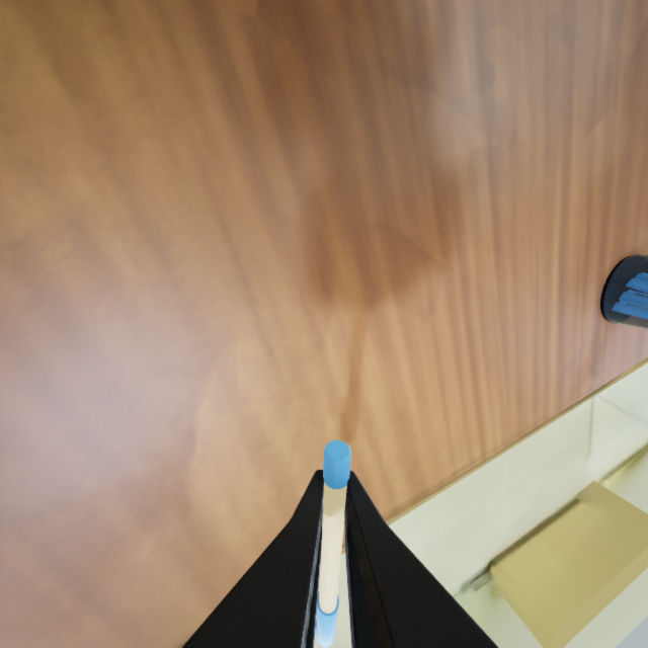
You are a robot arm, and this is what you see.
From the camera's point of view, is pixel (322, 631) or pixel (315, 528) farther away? The farther one is pixel (322, 631).
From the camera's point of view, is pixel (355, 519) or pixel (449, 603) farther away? The farther one is pixel (355, 519).
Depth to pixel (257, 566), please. It's about 51 mm away.
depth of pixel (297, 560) It's about 53 mm away.
